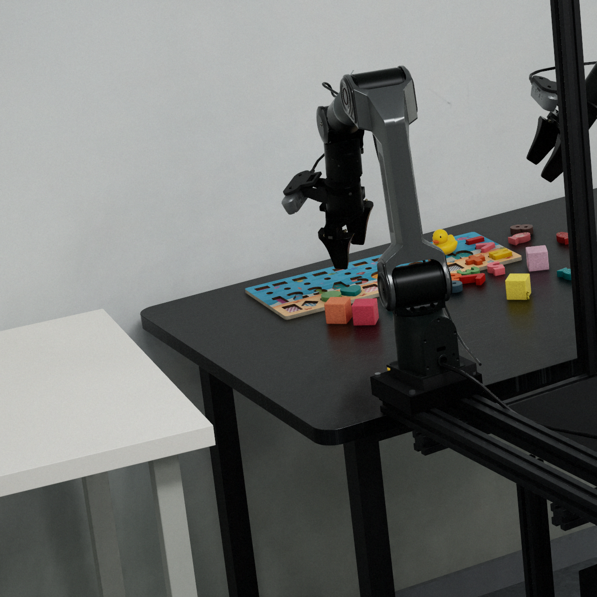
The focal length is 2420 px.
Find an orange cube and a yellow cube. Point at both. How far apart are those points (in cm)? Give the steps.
Orange cube: at (338, 305), depth ≈ 391.0 cm
Yellow cube: at (519, 288), depth ≈ 392.8 cm
Offset across the image ≈ 29.5 cm
Depth offset = 392.8 − 391.0 = 1.8 cm
Distance = √(offset across the image² + depth offset²) = √(29.5² + 1.8²) = 29.6 cm
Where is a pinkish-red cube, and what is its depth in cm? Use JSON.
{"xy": [366, 317], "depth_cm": 389.6}
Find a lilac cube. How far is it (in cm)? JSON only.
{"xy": [539, 263], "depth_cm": 405.5}
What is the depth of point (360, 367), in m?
3.728
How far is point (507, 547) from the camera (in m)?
4.602
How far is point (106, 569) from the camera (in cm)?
410.0
